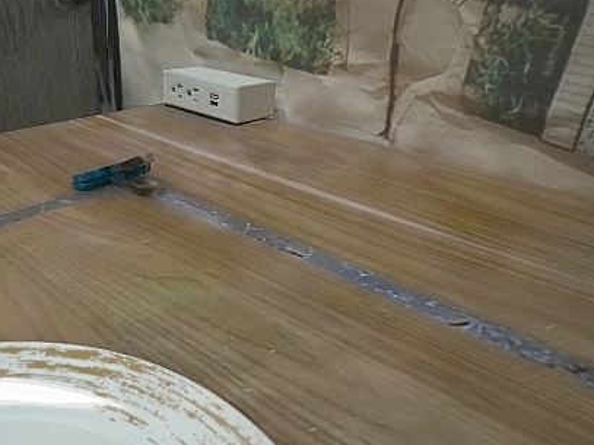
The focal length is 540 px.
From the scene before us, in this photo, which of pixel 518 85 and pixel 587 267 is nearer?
pixel 587 267

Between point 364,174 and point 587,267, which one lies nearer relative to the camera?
point 587,267

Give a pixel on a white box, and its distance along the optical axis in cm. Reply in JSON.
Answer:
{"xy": [186, 85], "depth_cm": 68.1}

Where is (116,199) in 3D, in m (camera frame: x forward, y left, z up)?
(0.428, 0.150, 0.019)

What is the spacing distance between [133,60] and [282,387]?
0.74m

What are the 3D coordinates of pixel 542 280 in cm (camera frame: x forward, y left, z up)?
(36.6, -15.5, -3.8)

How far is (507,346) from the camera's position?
298 mm

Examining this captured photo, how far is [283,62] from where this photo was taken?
2.168 feet

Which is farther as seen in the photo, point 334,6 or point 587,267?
point 334,6

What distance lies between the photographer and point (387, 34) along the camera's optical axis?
0.55 m

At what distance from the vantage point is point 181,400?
0.708 feet

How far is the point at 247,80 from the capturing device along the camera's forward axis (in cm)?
66.9

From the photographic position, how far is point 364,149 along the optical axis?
0.60m

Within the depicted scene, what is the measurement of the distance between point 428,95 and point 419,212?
0.17 meters

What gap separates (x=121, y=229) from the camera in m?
0.38

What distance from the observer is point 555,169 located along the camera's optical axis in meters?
0.53

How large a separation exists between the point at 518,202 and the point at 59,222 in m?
0.38

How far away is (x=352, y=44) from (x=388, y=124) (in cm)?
9.5
